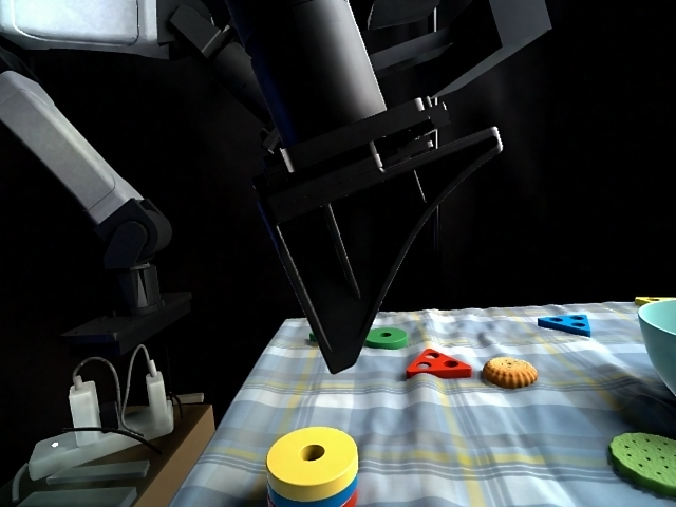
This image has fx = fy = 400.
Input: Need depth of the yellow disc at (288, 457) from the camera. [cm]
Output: 19.3 cm
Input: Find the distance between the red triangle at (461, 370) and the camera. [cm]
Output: 31.4 cm
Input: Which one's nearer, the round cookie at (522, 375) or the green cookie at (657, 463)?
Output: the green cookie
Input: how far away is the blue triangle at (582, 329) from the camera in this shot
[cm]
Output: 37.9 cm
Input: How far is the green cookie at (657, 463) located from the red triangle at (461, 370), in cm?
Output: 13.1 cm
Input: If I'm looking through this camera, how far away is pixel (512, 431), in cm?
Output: 24.0 cm
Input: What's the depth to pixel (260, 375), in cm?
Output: 34.4 cm
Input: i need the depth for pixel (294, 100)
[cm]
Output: 18.3 cm
